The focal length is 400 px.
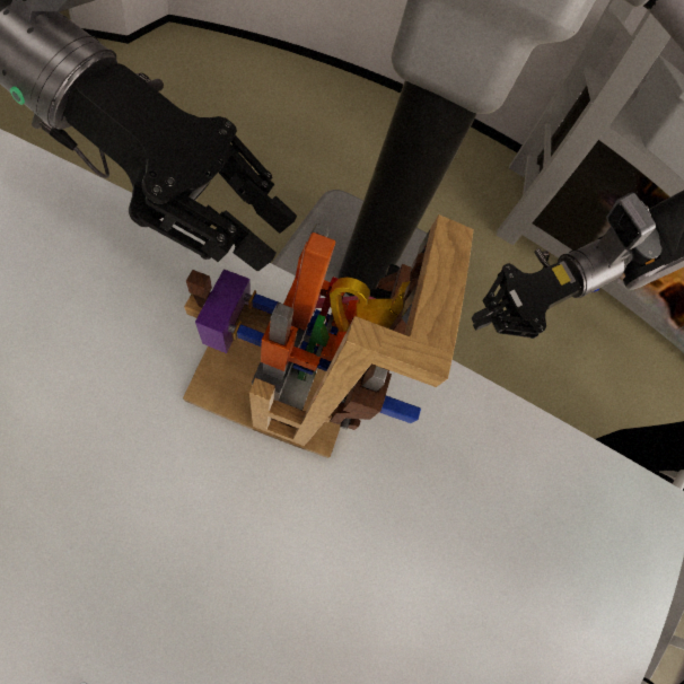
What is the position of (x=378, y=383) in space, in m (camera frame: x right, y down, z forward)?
(0.022, 0.024, 0.235)

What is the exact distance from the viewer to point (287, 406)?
32.2 centimetres

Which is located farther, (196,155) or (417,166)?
(417,166)

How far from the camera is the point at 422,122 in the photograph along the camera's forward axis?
54.8cm

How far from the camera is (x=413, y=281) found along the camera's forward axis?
0.643 feet

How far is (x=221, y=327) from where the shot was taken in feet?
0.96

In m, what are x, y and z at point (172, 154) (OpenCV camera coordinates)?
(-0.088, -0.097, 0.178)

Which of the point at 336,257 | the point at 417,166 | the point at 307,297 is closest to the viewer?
the point at 307,297

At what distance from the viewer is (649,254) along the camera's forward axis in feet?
1.30

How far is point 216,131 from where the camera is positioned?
0.20 m

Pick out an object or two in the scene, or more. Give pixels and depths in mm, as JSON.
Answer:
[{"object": "purple block", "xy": [217, 335], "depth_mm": 299}]

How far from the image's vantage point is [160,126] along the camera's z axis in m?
0.18

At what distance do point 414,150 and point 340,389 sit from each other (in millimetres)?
532

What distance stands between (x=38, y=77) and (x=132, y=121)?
0.209ft

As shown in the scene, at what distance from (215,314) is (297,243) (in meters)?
0.85

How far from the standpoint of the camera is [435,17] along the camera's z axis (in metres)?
0.38

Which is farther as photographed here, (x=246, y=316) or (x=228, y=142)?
(x=246, y=316)

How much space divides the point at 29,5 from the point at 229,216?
174 mm
